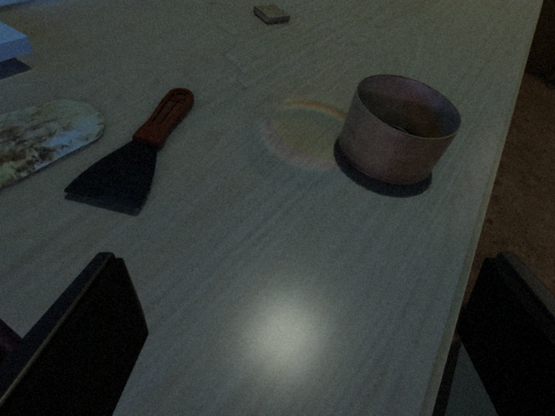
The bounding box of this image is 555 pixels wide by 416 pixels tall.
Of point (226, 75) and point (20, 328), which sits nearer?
point (20, 328)

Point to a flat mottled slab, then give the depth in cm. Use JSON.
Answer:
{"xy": [66, 133], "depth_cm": 32.2}

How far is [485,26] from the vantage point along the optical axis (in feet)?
2.483

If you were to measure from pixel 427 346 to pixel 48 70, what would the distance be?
1.540 ft

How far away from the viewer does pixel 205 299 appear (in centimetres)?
23.8

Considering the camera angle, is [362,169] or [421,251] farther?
[362,169]

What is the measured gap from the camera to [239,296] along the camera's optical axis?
24.3 cm

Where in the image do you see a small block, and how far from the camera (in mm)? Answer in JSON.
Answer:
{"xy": [272, 13], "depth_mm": 572}

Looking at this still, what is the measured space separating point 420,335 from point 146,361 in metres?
0.189

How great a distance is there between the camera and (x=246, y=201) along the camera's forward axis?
0.303 metres

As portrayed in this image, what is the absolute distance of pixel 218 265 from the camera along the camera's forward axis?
0.258 metres

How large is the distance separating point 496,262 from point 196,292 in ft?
0.666

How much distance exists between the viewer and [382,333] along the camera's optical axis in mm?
239

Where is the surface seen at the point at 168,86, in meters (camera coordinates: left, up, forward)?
(0.129, 0.144, 0.402)

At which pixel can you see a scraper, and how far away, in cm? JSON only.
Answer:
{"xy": [123, 165], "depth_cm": 30.2}

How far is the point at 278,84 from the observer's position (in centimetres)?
44.5

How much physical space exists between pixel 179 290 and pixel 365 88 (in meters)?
0.290

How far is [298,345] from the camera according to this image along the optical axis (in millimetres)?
226

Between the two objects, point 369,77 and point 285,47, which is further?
point 285,47

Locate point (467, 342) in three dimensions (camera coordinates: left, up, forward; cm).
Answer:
(-5.1, -3.6, 8.7)
